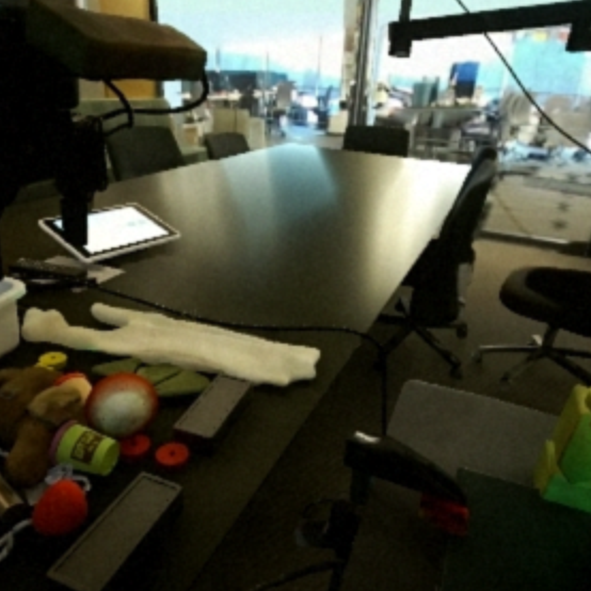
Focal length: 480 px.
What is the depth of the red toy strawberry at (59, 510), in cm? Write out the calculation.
Actual span ~ 4.7 cm
Edge pixels: (59, 480), (59, 535)
Apparent span = 535 - 480 = 55 px
Distance from the camera = focal length * actual span / apparent span = 480 * 4.7 / 55 = 41.0 cm
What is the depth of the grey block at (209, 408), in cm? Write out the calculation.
Actual span ~ 5.8 cm
Edge pixels: (196, 399), (234, 426)
Apparent span = sqrt((234 - 196)**2 + (426 - 399)**2) = 47 px
Distance from the camera = focal length * actual span / apparent span = 480 * 5.8 / 47 = 59.2 cm
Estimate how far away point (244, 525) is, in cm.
135.3
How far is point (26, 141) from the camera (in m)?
0.32
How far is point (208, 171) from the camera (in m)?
2.19
